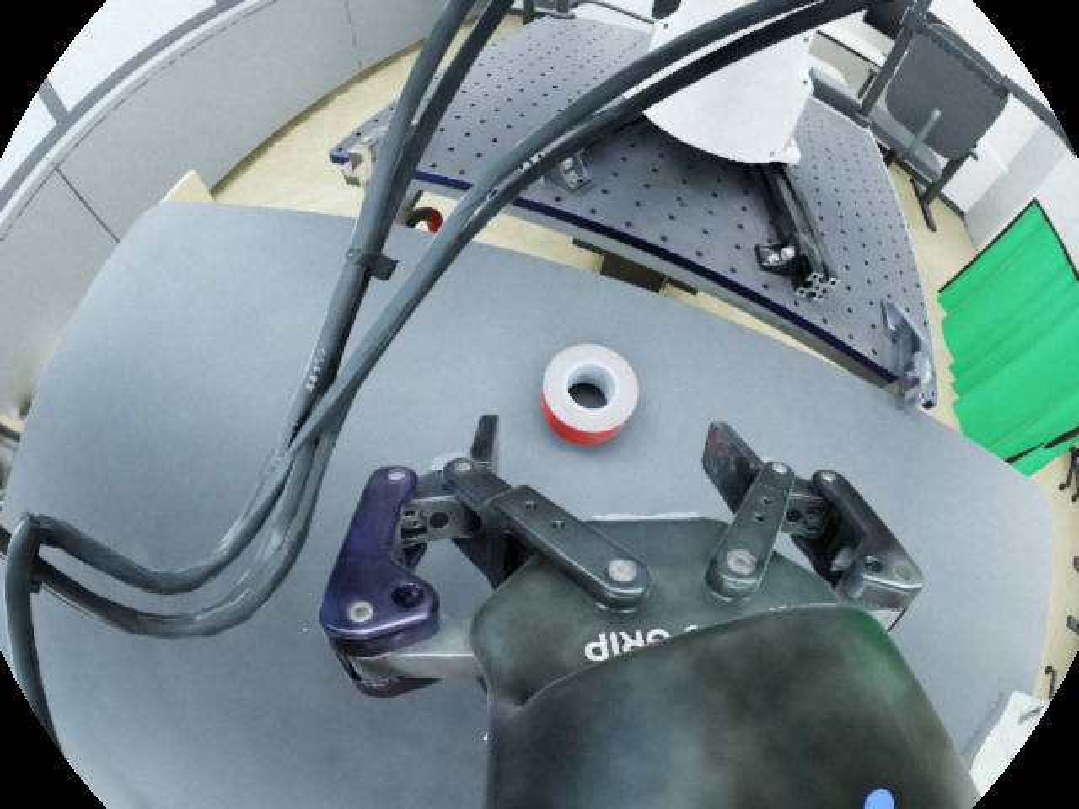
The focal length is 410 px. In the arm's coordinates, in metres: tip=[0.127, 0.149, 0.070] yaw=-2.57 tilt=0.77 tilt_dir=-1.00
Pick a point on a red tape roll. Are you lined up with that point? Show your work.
Red tape roll: at (616, 386)
Going straight down, the gripper lands at: (583, 457)
Offset right in the image ≈ 0.014 m
Offset up in the image ≈ 0.034 m
Image right, in the arm's axes = (cos(yaw), sin(yaw)) = (cos(-2.57), sin(-2.57)) = (-0.841, -0.541)
Image up, in the arm's axes = (-sin(yaw), cos(yaw)) = (0.541, -0.841)
Move = offset right × image right + offset up × image up = 0.014 × (-0.841, -0.541) + 0.034 × (0.541, -0.841) = (0.007, -0.036) m
Target = tip + move = (0.127, 0.149) + (0.007, -0.036) = (0.134, 0.113) m
Length of the move = √(0.007² + (-0.036)²) = 0.037 m
Lined up (within 0.02 m)? 0.037 ≥ 0.02, so no
